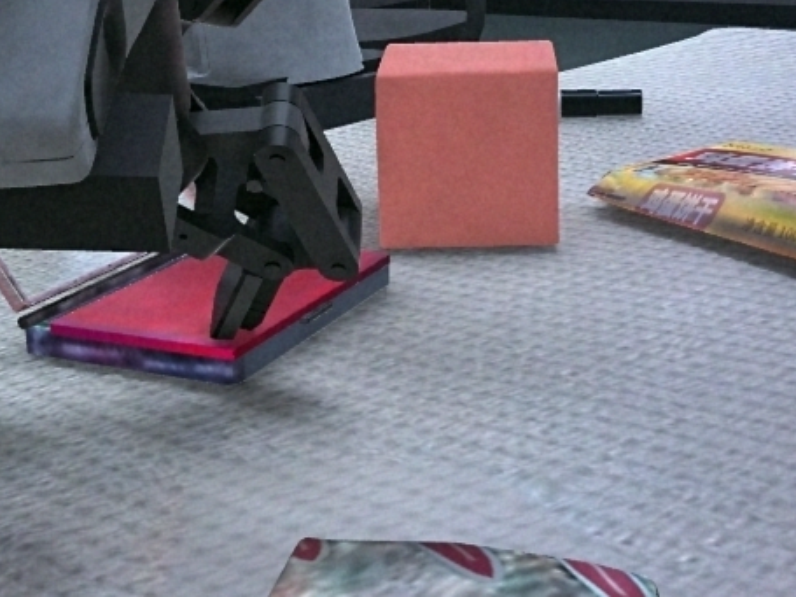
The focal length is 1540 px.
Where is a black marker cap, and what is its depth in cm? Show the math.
Location: (632, 104)
Edges: (562, 103), (642, 103)
Apparent size = 642 - 562 = 80 px
True size ≈ 4.3 cm
Depth = focal length * true size / apparent size = 1540 * 4.3 / 80 = 82.8 cm
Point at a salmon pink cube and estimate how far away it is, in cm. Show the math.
Location: (480, 97)
Edges: (376, 146), (557, 142)
Apparent size = sqrt((557 - 376)^2 + (146 - 142)^2) = 181 px
True size ≈ 7.1 cm
Depth = focal length * true size / apparent size = 1540 * 7.1 / 181 = 60.4 cm
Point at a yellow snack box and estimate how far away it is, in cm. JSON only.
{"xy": [770, 179], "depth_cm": 60.5}
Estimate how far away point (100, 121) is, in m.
0.325
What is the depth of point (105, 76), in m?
0.331
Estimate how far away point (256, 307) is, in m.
0.469
